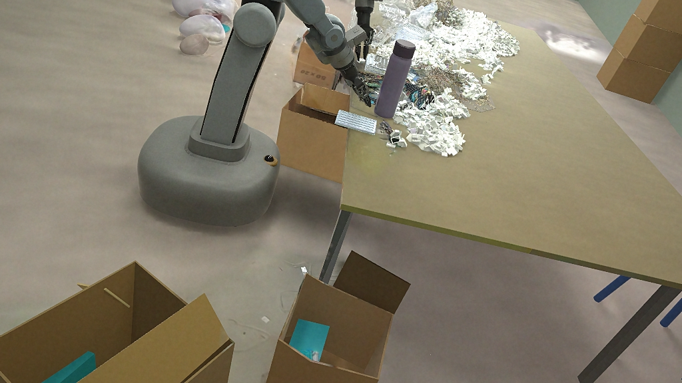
1. So how far away from us is the plastic bag at column 419, row 17 in this picture?
~2.54 m
2. How far does the camera sit from the empty white tray at column 351, row 120?
~1.54 m
3. Guess how far the spot at column 202, row 196 is from the lens.
~1.86 m
4. What's the z-distance of the purple flask at column 393, row 78 from the camera?
~1.54 m
